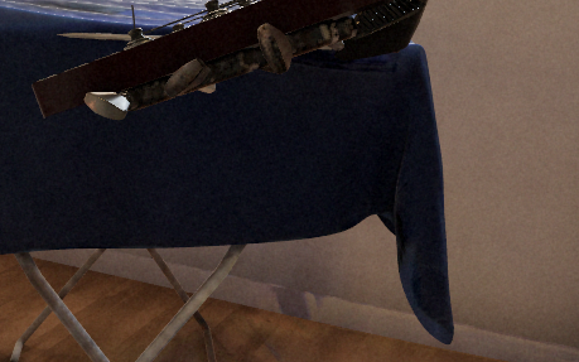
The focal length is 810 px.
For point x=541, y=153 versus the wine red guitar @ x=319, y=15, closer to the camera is the wine red guitar @ x=319, y=15.
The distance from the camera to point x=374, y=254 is 7ft.
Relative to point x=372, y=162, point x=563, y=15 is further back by 2ft.
